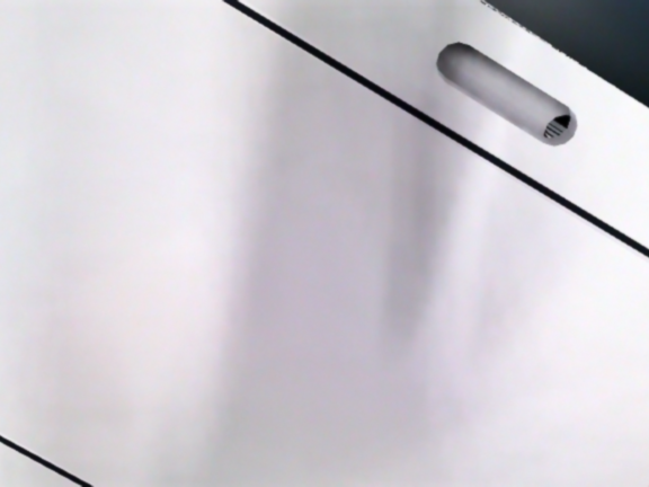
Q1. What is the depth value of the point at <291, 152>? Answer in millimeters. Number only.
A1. 116

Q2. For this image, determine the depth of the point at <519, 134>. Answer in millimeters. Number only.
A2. 112

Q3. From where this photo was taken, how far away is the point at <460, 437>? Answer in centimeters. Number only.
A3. 12.6

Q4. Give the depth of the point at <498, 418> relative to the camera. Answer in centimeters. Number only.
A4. 12.4

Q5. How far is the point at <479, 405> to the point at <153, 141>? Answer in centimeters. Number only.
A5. 5.7

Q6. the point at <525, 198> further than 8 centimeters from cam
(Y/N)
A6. Y

